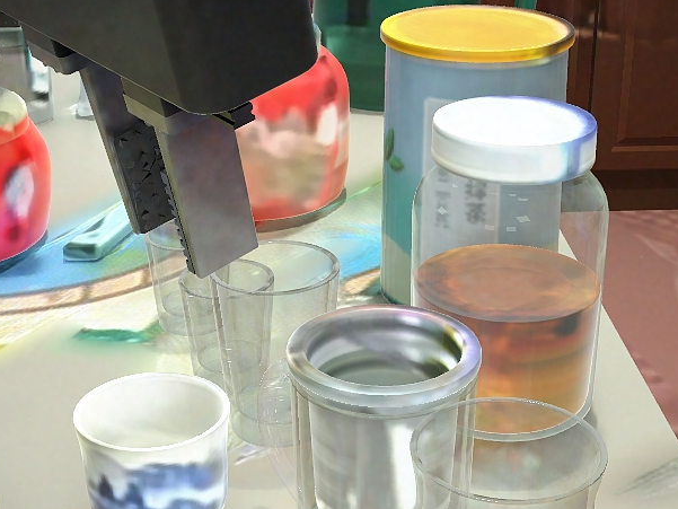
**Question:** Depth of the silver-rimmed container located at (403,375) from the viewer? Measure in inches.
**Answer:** 20.9 inches.

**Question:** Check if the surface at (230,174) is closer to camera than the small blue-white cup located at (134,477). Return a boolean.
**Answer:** True

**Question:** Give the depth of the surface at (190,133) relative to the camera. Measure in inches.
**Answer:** 15.3 inches.

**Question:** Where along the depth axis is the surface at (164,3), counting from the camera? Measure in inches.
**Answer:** 12.6 inches.

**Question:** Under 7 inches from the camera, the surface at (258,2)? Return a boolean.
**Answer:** False

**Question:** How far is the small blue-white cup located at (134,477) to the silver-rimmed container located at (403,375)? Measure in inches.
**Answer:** 4.6 inches.

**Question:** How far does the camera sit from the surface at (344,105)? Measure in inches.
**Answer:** 33.9 inches.

